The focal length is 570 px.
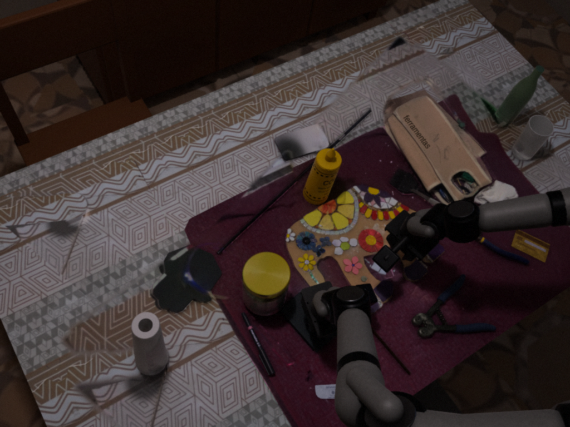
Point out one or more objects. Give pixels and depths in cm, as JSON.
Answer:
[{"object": "paper towel roll", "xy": [146, 353], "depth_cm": 104.7}, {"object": "blue handled tile nippers", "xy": [430, 324], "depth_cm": 124.4}, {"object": "green bottle", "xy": [520, 97], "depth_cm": 143.8}, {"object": "drinking glass", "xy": [534, 135], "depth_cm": 141.7}, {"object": "beige tool container", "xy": [438, 162], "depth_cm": 140.3}]

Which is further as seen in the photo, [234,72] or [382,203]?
[234,72]

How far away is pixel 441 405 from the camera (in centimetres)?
178.3

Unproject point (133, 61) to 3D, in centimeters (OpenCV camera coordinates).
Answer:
(-45.2, -45.2, 170.0)

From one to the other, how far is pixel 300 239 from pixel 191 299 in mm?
283

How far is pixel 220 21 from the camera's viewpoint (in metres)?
2.175

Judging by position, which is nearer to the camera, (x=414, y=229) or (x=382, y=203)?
(x=414, y=229)

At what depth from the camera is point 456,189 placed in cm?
138.5

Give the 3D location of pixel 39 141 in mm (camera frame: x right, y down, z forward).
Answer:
(-750, -220, 1740)

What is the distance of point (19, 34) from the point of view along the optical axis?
141.4 centimetres

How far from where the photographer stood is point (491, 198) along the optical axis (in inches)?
55.11

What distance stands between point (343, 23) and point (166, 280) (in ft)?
6.413

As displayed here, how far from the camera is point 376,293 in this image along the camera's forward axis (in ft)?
4.175

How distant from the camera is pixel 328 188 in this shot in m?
1.304

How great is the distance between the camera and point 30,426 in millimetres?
1795

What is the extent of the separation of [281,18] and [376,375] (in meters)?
1.890

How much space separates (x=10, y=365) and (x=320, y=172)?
1.306 meters

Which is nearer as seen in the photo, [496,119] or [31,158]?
[496,119]
